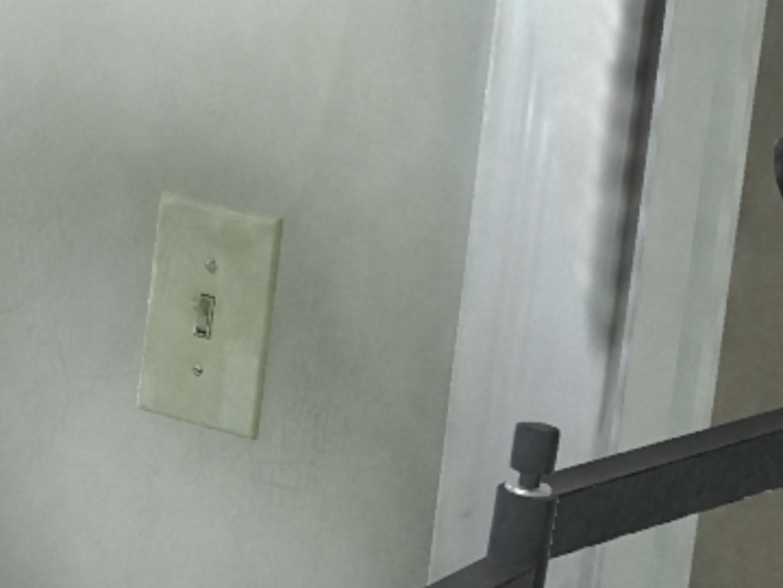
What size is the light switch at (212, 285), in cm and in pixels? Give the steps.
Real size ≈ 12.5 cm
Opposite edges: (196, 424), (222, 204)
Size in pixels = √((222 - 196)² + (424 - 204)²) = 222 px
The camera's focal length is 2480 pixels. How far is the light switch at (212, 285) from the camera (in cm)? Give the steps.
Depth = focal length · real size / size in pixels = 2480 · 12.5 / 222 = 139.6 cm
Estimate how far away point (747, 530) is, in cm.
249.5
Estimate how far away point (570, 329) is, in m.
1.265
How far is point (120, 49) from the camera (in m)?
1.404
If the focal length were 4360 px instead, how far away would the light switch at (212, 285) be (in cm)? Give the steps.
Depth = focal length · real size / size in pixels = 4360 · 12.5 / 222 = 245.5 cm
